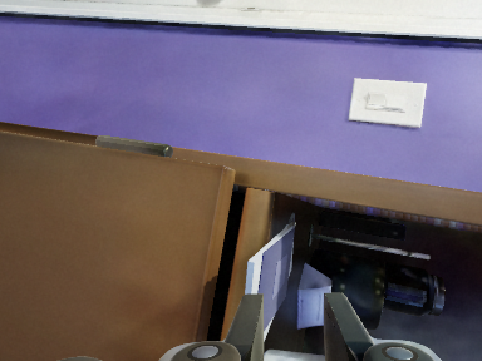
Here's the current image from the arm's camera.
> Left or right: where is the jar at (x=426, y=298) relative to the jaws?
Pretty sure it's right.
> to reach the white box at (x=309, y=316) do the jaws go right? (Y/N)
Y.
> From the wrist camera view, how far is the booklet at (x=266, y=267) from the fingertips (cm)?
My estimate: 5.4 centimetres.
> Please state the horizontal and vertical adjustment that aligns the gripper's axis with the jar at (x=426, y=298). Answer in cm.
Go 18.1 centimetres to the right and 8.9 centimetres down.
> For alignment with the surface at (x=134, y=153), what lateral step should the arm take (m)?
Probably 0.082 metres to the left.
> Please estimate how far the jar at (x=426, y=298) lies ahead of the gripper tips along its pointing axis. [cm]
About 32.2 centimetres, forward only.
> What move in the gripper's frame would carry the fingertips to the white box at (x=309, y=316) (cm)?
The TCP reaches the white box at (x=309, y=316) after a tool-frame translation of 2.6 centimetres to the right, 9.9 centimetres down and 28.7 centimetres forward.
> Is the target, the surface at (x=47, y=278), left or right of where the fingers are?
Looks like left.
